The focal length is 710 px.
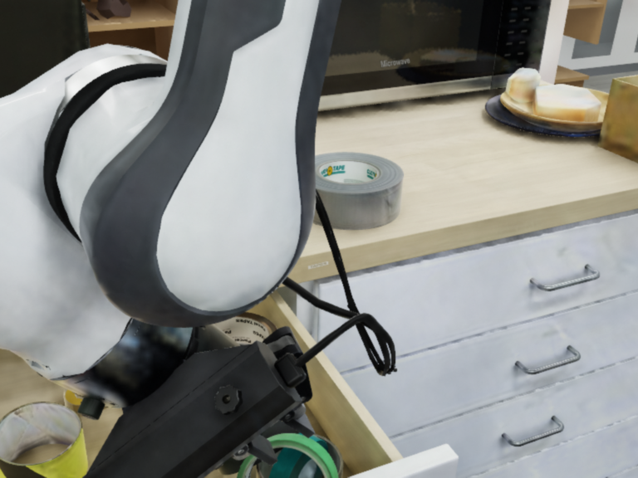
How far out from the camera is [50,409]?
726mm

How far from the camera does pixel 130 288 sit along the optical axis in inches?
11.29

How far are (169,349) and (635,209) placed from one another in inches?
33.71

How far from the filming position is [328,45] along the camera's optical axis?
11.57 inches

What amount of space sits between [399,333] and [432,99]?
0.600 metres

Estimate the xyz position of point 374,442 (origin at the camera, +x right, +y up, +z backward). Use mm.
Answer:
(51, -190, -663)

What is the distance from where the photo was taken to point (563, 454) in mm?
1239

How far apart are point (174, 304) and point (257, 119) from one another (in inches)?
3.24

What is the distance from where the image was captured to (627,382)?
122.7cm

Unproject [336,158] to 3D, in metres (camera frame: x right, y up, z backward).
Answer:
(0.024, 0.107, -0.948)

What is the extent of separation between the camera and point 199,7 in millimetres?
262

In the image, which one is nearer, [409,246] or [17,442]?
[17,442]

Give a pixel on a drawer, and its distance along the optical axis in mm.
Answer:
(506,431), 1135 mm

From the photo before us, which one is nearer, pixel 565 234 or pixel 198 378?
pixel 198 378

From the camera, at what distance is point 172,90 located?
0.273 metres

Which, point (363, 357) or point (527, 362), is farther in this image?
point (527, 362)

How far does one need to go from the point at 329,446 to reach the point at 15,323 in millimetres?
420

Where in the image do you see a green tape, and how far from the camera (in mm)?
(297, 443), 632 mm

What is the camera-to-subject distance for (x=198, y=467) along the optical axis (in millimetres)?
381
